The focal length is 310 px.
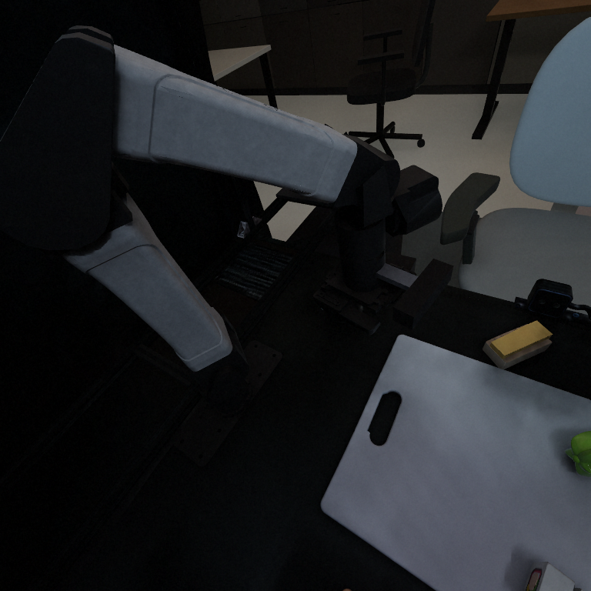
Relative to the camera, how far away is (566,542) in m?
0.313

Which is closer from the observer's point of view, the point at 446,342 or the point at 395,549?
the point at 395,549

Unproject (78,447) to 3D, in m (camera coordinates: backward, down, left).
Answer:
(-0.483, 0.236, 0.336)

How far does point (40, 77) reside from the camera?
153mm

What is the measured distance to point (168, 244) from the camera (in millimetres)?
640

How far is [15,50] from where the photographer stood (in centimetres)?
36.7

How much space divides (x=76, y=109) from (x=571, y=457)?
53.4 centimetres

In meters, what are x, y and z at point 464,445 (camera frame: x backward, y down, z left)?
(-0.384, 0.185, -0.208)

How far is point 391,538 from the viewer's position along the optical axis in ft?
1.114

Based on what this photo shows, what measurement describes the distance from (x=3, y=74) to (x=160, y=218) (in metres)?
0.264

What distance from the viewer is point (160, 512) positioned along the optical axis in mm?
403

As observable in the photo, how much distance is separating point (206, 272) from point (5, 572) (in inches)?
20.55

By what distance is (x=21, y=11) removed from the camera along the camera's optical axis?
35.1 cm

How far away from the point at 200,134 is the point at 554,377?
0.519 metres

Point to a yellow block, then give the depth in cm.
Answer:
(521, 335), 43.6 cm

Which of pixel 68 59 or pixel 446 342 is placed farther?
pixel 446 342

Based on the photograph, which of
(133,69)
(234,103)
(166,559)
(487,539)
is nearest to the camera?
(133,69)

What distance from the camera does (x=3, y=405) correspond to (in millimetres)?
466
